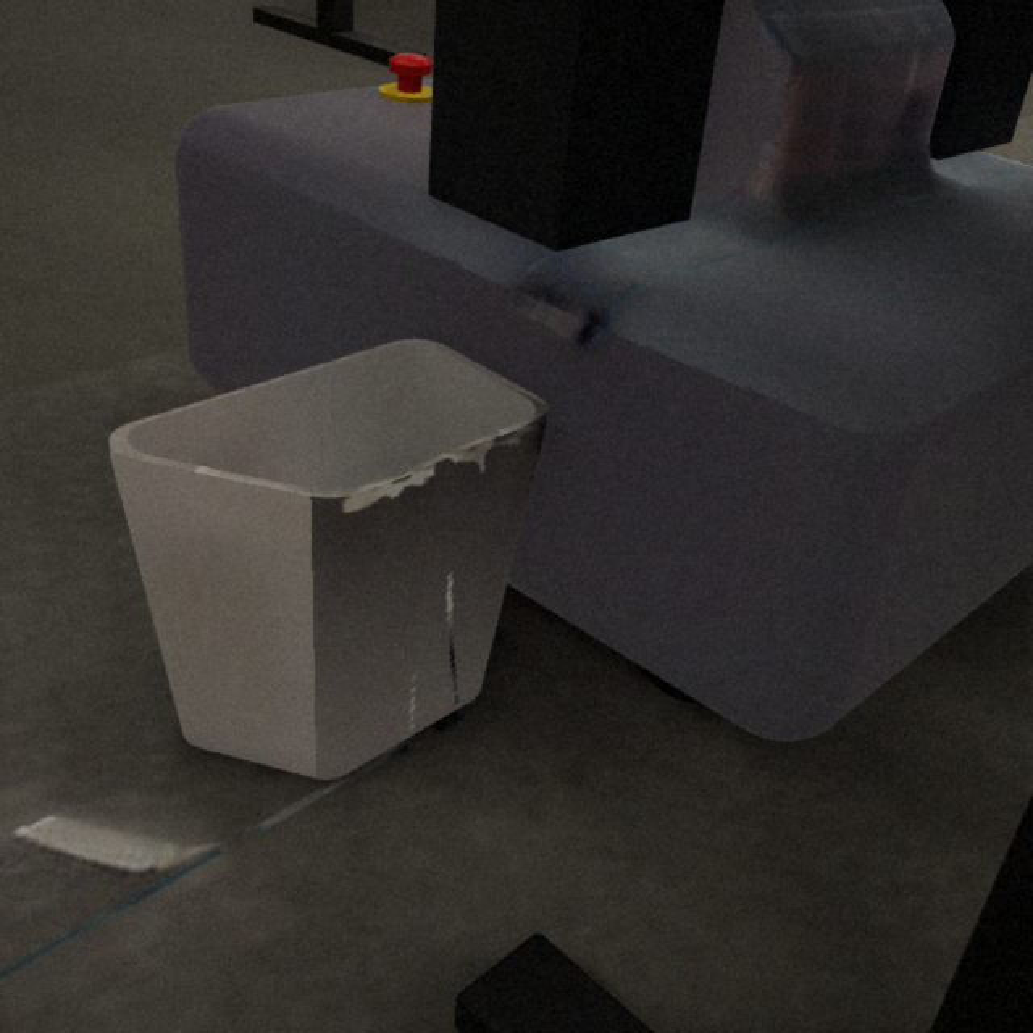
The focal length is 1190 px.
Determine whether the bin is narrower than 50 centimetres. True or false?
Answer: True.
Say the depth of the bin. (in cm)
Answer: 75.7 centimetres.
